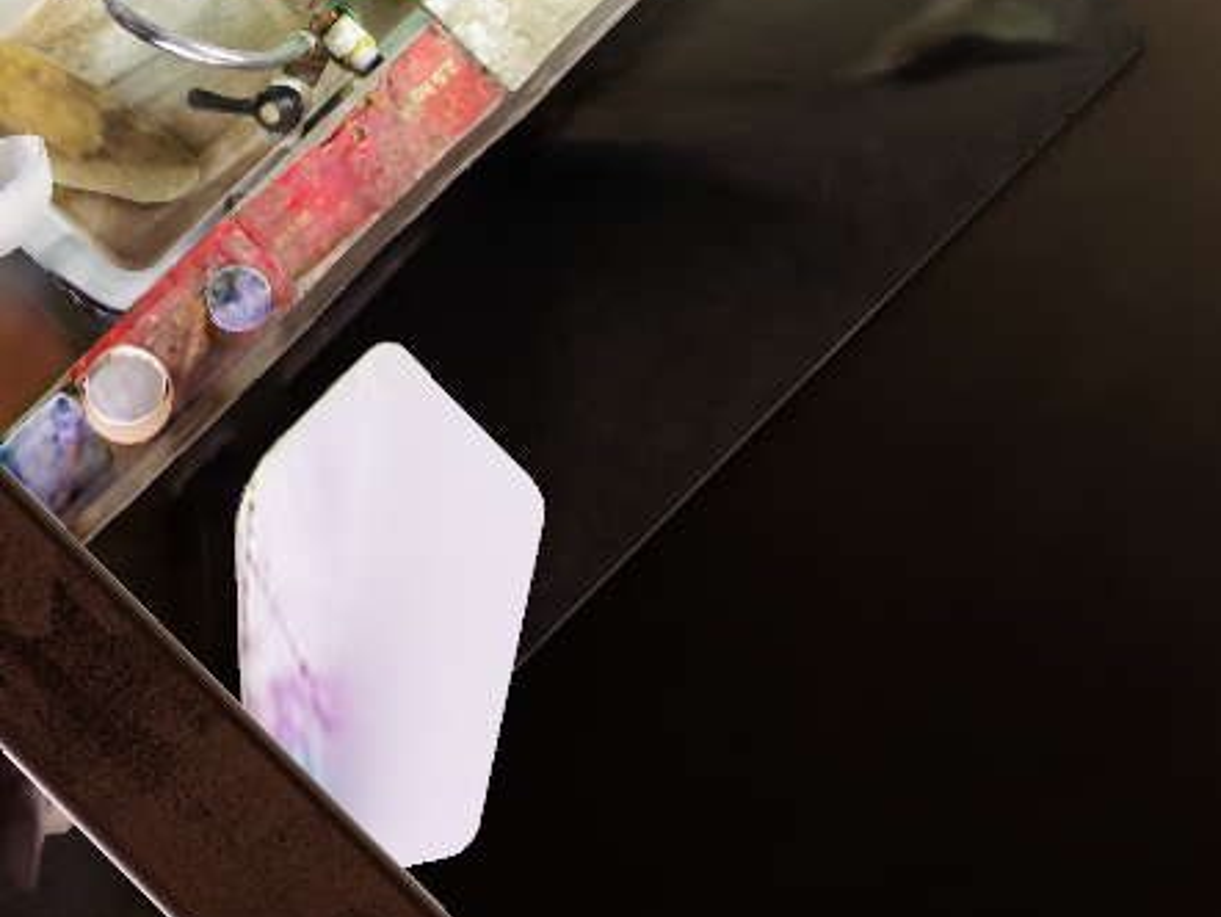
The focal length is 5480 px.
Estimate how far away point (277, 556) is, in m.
4.442
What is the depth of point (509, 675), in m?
4.441
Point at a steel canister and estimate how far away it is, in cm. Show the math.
Pixel: (250, 296)
Opposite edges: (204, 298), (270, 298)
Size in pixels = 270 - 204 = 66 px
Actual size ≈ 5.3 cm
Distance from the camera = focal length · actual size / size in pixels = 5480 · 5.3 / 66 = 440.1 cm
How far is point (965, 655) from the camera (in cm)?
455.8
